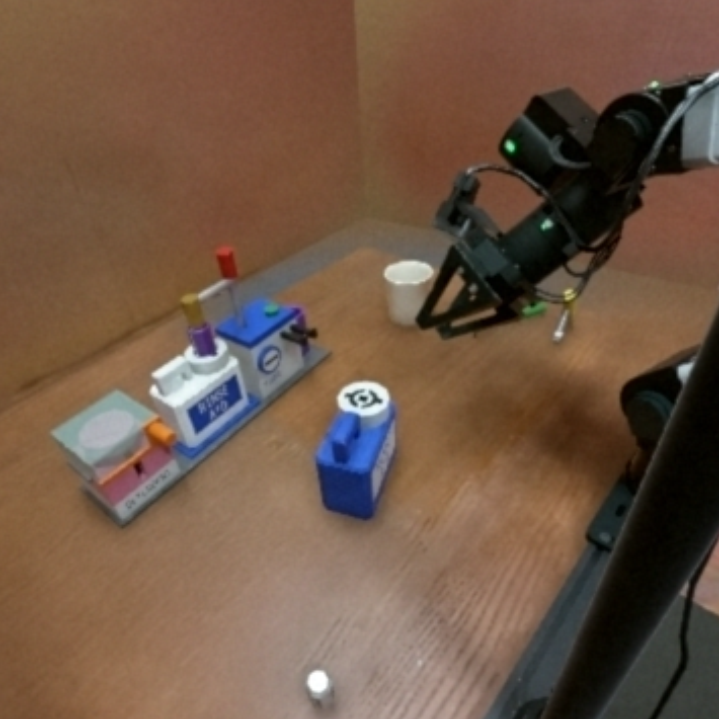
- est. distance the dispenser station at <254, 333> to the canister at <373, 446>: 241 millimetres
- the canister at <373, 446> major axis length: 144 millimetres
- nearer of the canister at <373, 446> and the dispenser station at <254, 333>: the canister
